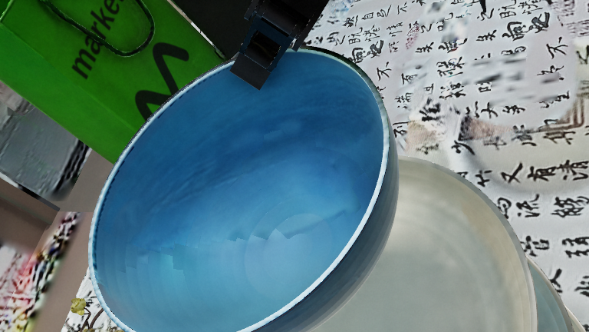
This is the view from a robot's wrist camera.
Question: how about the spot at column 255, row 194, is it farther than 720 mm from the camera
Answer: no

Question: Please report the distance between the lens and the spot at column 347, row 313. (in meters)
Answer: roughly 0.343 m

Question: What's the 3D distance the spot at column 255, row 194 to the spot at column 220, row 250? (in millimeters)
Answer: roughly 36 mm

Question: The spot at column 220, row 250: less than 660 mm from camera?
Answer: yes

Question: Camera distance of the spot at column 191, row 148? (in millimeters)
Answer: roughly 337 mm

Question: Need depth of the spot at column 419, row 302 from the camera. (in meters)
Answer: roughly 0.323 m

